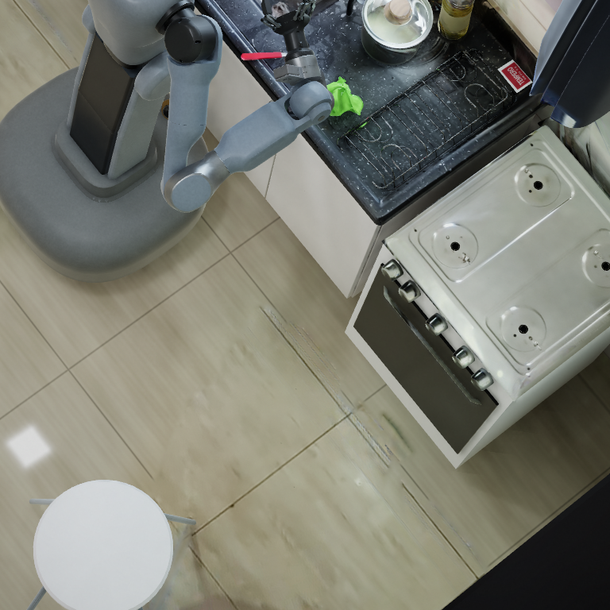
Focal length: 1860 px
<question>how far apart the red seasoning sachet at (507, 70) and the yellow oil bottle at (448, 25)
(A) 0.65 meters
(B) 0.35 meters
(C) 0.19 meters</question>
<answer>C</answer>
<question>Let me know the depth of the red seasoning sachet at (507, 70).
(A) 2.12 meters
(B) 10.21 meters
(C) 0.97 meters
(D) 4.66 meters</question>
<answer>D</answer>
<question>Can you tell if point (89, 216) is more than 6.7 meters away from the camera?
(A) No
(B) Yes</question>
<answer>A</answer>
<question>I want to know how far point (182, 218) is from the camera.
(A) 5.12 meters
(B) 10.31 meters</question>
<answer>A</answer>
<question>i need the depth for the yellow oil bottle at (448, 25)
(A) 4.60 meters
(B) 6.66 meters</question>
<answer>A</answer>
<question>depth from camera for point (449, 385)
(A) 20.10 meters
(B) 2.29 meters
(C) 4.72 meters
(D) 9.74 meters</question>
<answer>C</answer>
<question>the depth at point (516, 194)?
(A) 2.46 meters
(B) 4.56 meters
(C) 1.33 meters
(D) 0.71 meters</question>
<answer>B</answer>
